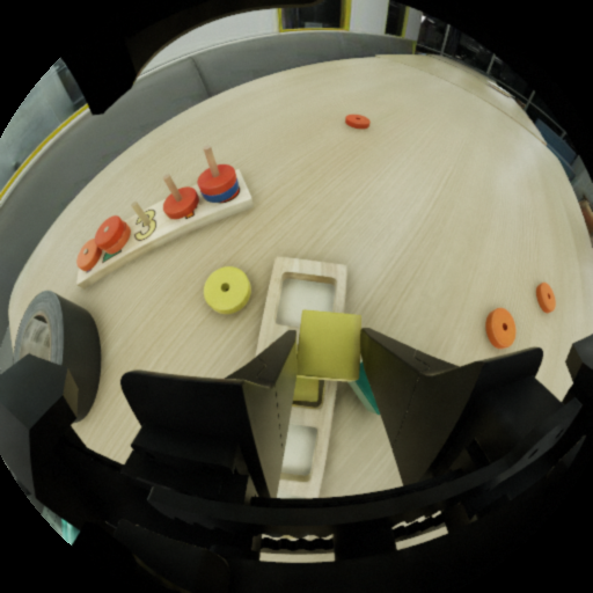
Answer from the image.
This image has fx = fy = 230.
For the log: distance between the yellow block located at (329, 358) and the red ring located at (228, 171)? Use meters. 0.18m.
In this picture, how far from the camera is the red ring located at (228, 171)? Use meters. 0.18m.
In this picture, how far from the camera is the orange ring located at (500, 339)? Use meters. 0.14m.
